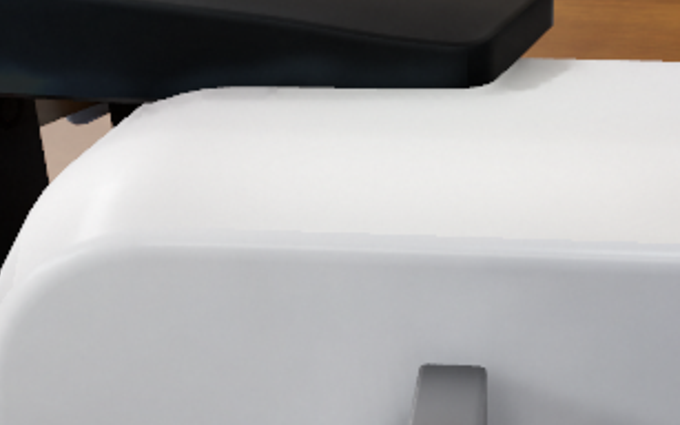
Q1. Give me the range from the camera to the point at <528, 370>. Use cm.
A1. 7.1

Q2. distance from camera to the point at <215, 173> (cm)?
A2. 7.4

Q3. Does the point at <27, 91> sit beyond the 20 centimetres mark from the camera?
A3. No.

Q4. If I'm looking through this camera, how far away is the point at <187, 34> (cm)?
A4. 8.4

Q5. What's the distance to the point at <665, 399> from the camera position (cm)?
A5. 7.1

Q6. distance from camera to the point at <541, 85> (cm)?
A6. 8.4

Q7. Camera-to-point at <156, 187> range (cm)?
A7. 7.4

